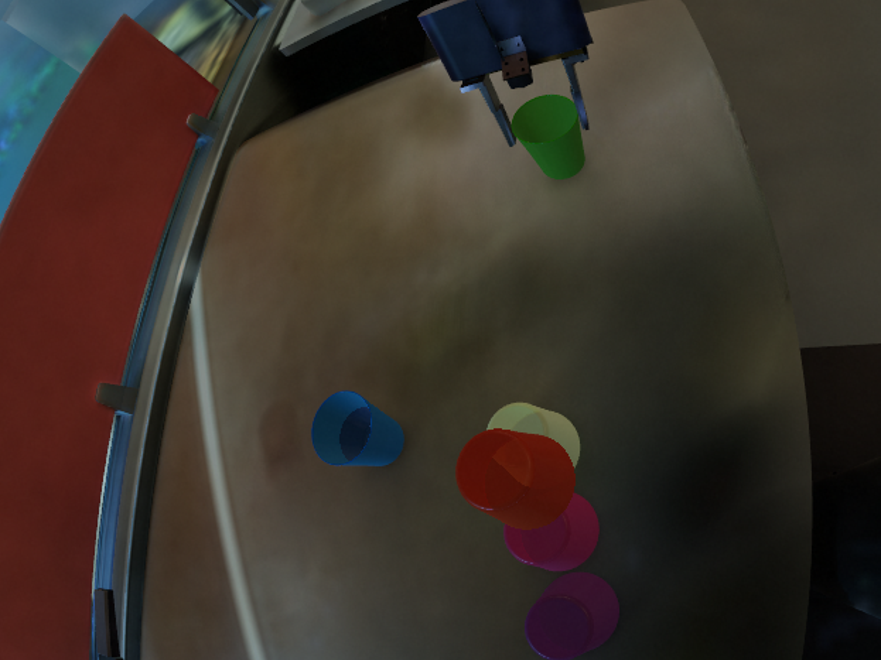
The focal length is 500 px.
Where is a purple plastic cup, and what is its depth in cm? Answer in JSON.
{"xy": [570, 607], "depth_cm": 34.2}
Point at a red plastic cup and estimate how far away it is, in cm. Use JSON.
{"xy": [512, 474], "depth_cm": 31.6}
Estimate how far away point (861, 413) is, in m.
0.54
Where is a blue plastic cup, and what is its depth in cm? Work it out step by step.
Pixel: (362, 427)
Edge pixels: (317, 409), (390, 463)
Apparent size = sqrt((390 - 317)^2 + (463 - 409)^2) = 91 px
Real size ≈ 10.1 cm
Distance from the camera = focal length * real size / apparent size = 500 * 10.1 / 91 = 55.5 cm
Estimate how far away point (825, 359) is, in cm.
59.3
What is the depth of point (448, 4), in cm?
40.2
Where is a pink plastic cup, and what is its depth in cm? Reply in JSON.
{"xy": [577, 541], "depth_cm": 38.0}
